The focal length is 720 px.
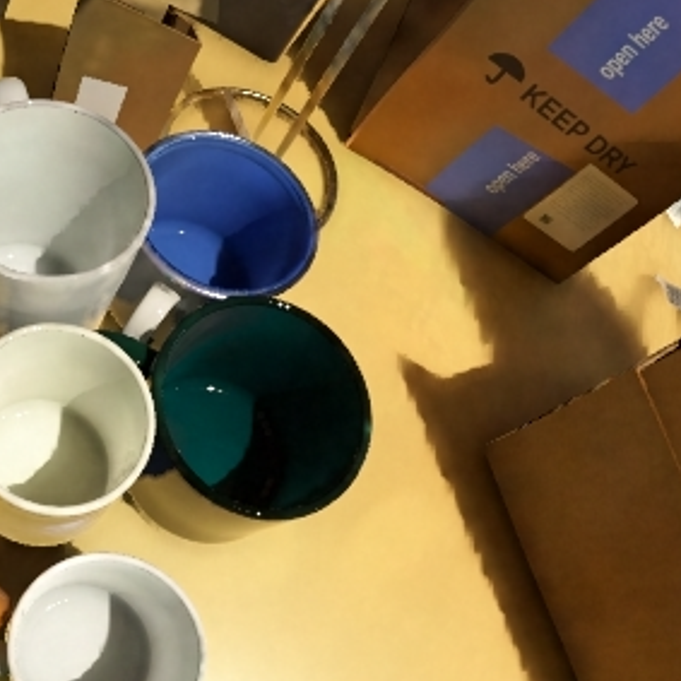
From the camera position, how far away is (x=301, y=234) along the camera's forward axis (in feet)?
1.215

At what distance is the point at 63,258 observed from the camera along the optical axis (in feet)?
1.234

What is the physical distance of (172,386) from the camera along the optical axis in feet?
1.250

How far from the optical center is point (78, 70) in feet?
1.196

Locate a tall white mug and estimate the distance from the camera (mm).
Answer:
(42,184), 326 mm

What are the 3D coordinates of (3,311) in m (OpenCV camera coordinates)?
(-0.135, -0.012, 0.269)

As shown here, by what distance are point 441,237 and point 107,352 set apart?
319mm

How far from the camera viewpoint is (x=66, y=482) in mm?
335

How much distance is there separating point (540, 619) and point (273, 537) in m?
0.196

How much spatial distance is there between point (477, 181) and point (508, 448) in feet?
0.655

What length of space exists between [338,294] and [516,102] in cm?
17.5

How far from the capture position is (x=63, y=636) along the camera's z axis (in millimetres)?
303

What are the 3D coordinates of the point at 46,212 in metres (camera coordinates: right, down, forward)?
(-0.150, -0.067, 0.346)

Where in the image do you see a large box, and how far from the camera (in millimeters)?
(518, 95), 447 millimeters

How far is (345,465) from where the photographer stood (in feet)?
1.058

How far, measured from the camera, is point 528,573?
45.2cm
